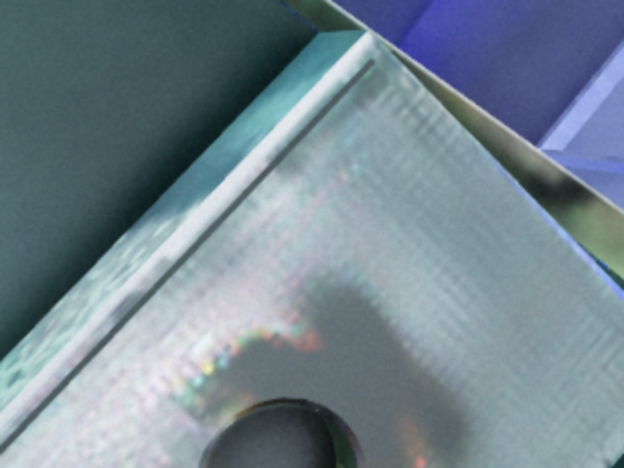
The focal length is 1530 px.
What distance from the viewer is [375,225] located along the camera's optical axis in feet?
0.723

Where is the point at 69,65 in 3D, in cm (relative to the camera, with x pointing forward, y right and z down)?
(23.0, -3.6, -2.5)

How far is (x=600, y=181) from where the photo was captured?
0.972m

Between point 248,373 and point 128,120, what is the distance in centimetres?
4.5

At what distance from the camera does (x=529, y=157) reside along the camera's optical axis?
257 millimetres

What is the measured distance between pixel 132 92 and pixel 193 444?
0.055 metres

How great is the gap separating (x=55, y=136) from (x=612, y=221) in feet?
0.318

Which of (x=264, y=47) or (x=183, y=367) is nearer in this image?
(x=183, y=367)

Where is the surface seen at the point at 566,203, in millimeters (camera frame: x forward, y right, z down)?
(260, 43, -5)

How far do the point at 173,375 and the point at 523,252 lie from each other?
0.055 meters

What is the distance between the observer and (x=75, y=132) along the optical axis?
9.11 inches

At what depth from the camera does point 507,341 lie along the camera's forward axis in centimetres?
22.9

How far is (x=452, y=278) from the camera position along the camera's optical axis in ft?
0.738

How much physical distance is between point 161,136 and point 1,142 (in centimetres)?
2.4

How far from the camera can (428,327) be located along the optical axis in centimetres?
22.5

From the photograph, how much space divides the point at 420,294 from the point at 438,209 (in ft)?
0.042

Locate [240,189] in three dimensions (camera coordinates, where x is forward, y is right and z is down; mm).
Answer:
(214, -10, -6)

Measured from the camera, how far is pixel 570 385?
23.3cm

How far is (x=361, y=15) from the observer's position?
72.7cm
